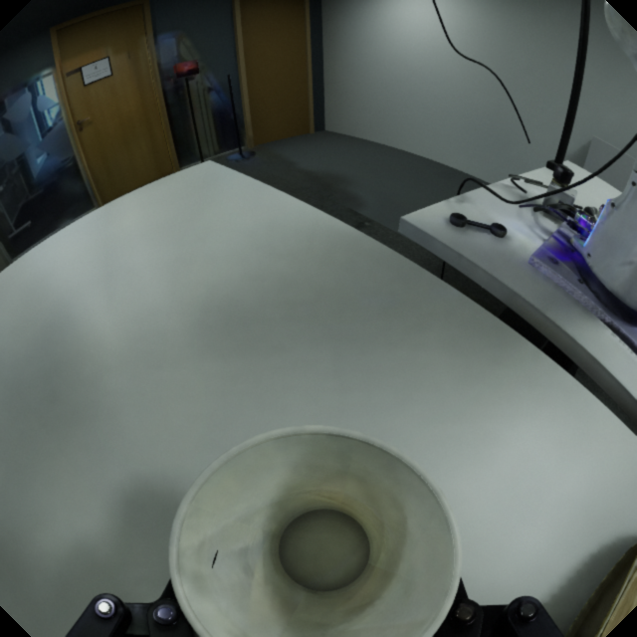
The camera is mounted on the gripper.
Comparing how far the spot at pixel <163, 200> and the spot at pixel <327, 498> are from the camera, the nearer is the spot at pixel <327, 498>.
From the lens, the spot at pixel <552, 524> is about 0.14 m away.
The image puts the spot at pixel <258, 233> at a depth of 0.40 m.
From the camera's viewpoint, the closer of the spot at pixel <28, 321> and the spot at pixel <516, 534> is the spot at pixel <516, 534>.
